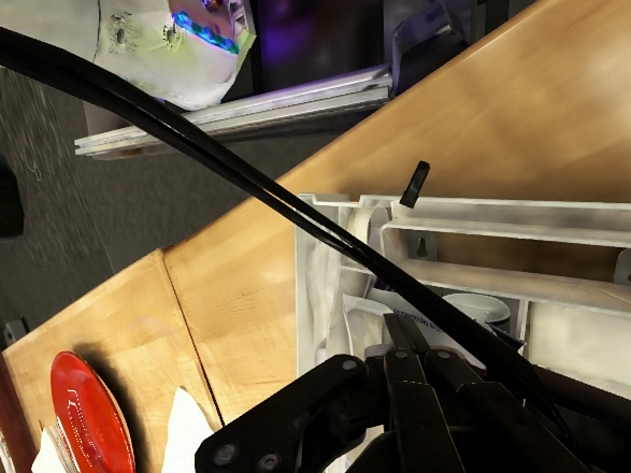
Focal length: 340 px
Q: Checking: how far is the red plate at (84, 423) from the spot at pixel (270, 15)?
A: approximately 68.7 cm
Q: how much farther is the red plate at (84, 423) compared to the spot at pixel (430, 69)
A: approximately 31.8 cm
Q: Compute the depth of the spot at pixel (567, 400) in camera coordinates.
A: approximately 9.2 cm
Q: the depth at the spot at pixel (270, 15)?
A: approximately 39.9 cm
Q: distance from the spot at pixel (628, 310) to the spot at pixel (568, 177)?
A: approximately 6.5 cm
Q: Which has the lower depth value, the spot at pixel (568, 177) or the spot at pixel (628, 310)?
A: the spot at pixel (628, 310)
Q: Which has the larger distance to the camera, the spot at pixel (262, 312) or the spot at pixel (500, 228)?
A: the spot at pixel (262, 312)
